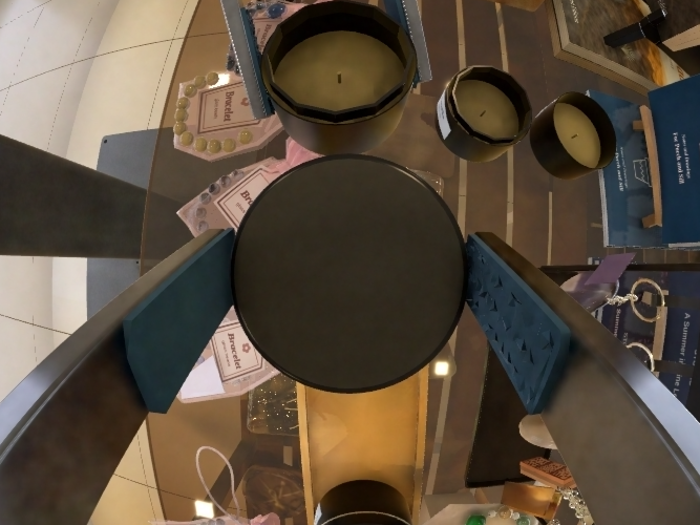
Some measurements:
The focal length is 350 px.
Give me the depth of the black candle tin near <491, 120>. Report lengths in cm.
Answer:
about 22.7 cm
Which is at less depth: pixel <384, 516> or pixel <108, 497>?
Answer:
pixel <384, 516>
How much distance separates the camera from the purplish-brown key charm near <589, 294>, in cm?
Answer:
about 16.1 cm
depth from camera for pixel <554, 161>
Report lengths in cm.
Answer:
about 22.5 cm
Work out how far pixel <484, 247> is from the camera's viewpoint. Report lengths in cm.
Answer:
about 8.2 cm
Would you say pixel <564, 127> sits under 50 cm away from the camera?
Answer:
yes
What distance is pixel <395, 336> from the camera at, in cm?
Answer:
about 8.9 cm
